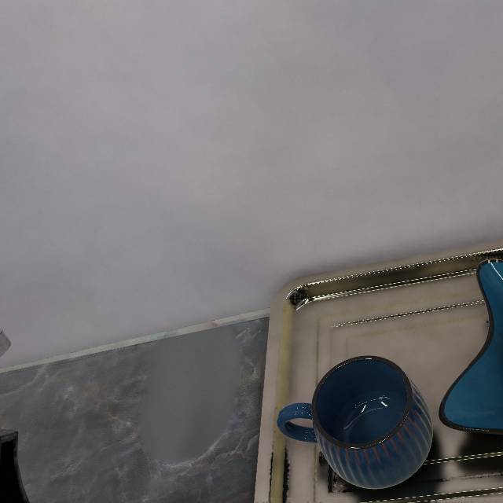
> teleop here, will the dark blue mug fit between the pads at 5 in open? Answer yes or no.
yes
